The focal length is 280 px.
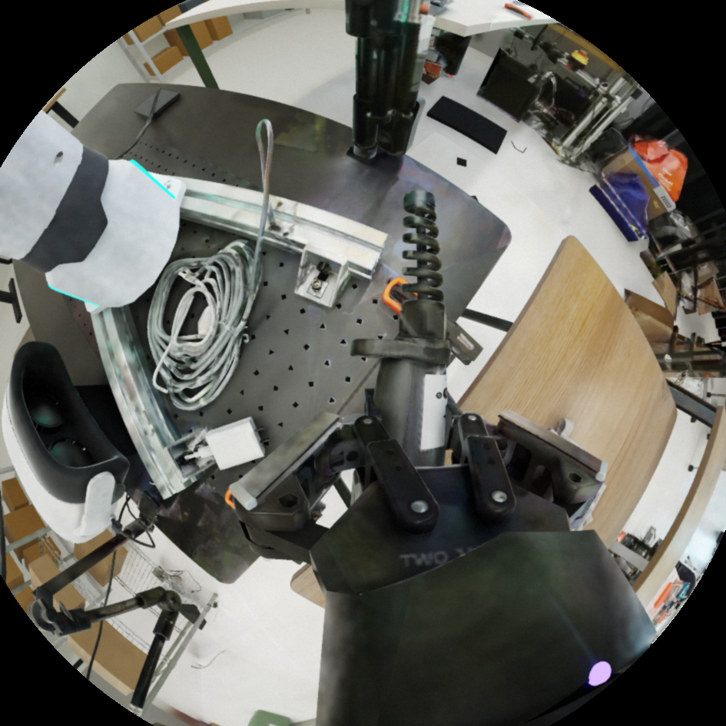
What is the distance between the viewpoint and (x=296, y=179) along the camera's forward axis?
285 millimetres

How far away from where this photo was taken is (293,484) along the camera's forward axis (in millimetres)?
81

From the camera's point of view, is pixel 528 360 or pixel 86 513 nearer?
pixel 86 513

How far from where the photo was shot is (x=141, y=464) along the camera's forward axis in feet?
0.834

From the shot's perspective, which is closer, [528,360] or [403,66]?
[403,66]

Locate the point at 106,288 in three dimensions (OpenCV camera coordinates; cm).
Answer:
(-24.9, -7.6, 18.4)

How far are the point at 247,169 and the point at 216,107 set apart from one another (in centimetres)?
21.3

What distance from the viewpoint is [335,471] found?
0.116m

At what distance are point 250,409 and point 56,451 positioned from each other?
8.34 inches

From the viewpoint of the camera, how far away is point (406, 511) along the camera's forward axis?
67 millimetres

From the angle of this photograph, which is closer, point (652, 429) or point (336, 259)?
point (336, 259)

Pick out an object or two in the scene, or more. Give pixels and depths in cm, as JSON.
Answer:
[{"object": "white charger", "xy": [240, 440], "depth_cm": 23.3}, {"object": "headset", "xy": [84, 476], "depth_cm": 12.0}]

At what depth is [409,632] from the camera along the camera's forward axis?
2.7 cm

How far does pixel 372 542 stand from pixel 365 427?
5.7cm

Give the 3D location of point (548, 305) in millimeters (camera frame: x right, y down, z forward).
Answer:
(232, -73, 293)

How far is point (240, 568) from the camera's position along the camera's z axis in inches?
10.37

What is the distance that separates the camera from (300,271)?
242mm

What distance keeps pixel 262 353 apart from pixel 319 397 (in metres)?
0.071
